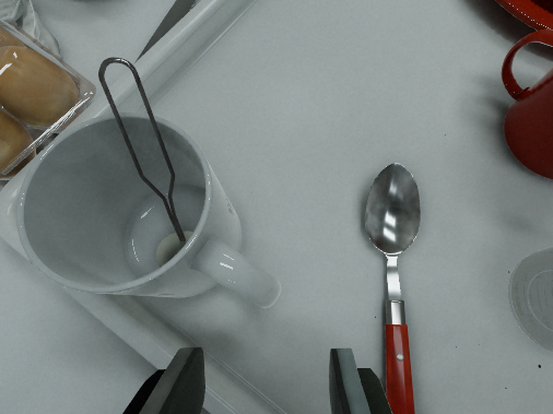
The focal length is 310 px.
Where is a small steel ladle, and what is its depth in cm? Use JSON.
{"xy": [171, 247], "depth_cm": 20.4}
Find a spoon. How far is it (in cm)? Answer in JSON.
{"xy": [387, 203], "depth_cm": 22.8}
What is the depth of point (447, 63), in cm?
27.3
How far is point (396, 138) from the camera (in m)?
0.251
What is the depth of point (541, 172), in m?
0.237
